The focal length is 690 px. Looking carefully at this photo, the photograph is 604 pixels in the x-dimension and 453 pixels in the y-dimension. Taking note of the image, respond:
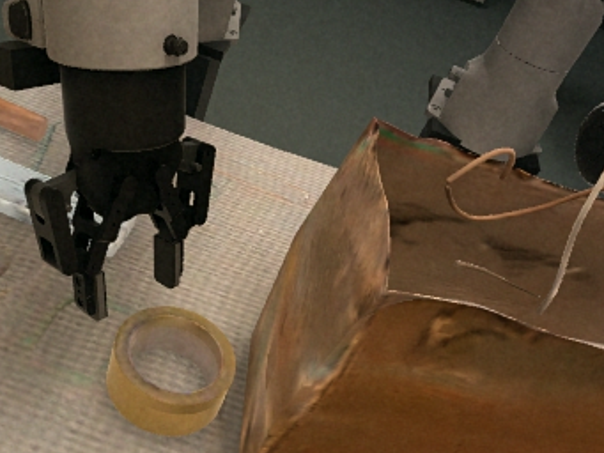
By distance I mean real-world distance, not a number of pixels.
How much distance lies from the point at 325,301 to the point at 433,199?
14.9 centimetres

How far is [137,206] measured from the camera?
0.437m

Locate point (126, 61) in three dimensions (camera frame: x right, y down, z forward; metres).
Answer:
(-0.094, -0.089, 0.364)

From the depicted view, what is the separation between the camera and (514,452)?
45.6 cm

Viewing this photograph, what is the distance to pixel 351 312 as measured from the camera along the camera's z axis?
37.2 centimetres

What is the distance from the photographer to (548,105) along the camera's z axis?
3.462 ft

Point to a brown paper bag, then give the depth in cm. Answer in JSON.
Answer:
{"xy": [491, 340], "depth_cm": 39.8}

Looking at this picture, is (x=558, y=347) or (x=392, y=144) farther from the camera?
(x=392, y=144)

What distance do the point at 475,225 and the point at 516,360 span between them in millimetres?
152

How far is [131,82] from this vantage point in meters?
0.376

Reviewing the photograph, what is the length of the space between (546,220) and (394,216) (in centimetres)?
10.5

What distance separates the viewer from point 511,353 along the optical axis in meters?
0.400

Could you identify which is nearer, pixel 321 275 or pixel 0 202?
pixel 321 275

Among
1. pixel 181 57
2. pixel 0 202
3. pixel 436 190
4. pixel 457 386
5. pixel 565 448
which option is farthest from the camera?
pixel 0 202

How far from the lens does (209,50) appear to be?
1.038 m

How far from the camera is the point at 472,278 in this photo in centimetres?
57.8

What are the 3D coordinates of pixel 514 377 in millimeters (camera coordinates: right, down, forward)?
(121, 88, 412)

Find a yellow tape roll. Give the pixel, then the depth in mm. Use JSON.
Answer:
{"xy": [154, 418], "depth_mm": 512}

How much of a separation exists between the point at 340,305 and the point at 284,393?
80mm
